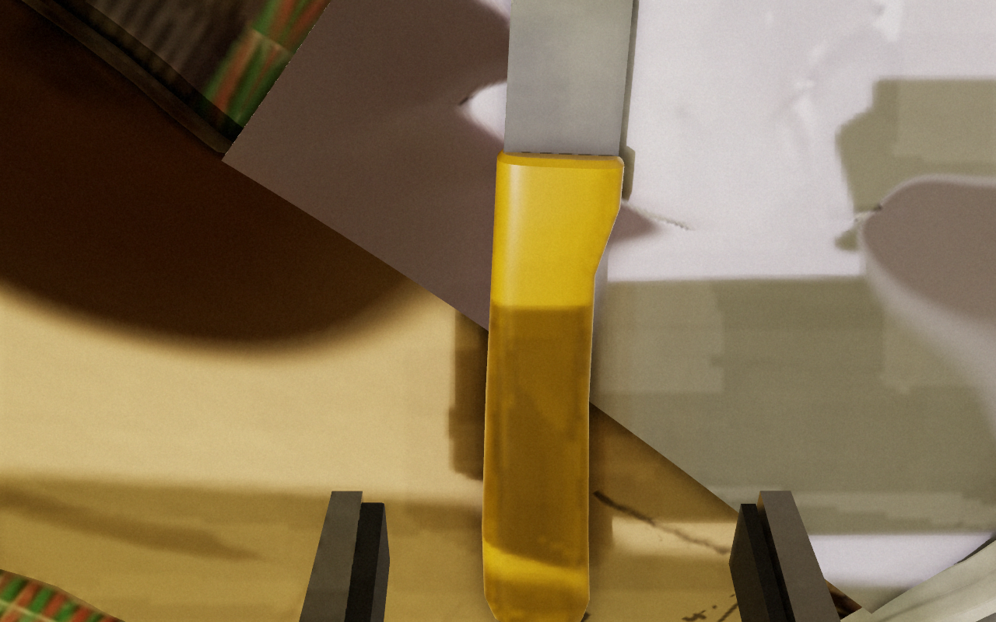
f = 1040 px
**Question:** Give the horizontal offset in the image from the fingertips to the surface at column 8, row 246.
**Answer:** left 9.4 cm

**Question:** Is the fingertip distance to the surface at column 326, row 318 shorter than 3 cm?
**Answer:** no

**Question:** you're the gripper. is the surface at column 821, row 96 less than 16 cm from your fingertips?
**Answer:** yes

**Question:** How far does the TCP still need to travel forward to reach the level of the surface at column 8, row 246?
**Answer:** 5.7 cm

